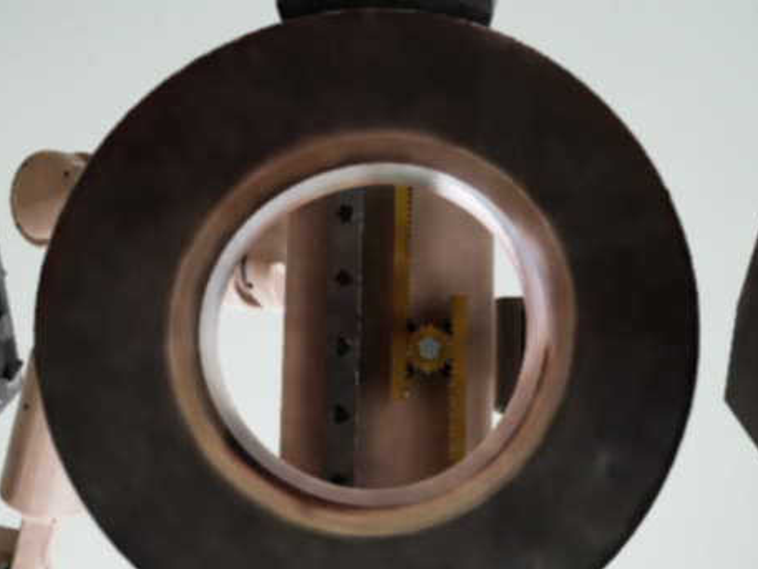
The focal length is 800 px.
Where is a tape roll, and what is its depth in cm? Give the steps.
Location: (402, 85)
Endpoints: (34, 302), (699, 302)
Span in pixels = 699 - 34 = 665 px
Physical span ~ 7.0 cm
Distance from the camera = focal length * physical span / span in pixels = 800 * 7.0 / 665 = 8.4 cm
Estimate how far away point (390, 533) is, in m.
0.082
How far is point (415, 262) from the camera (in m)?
0.185
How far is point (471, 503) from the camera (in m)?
0.083
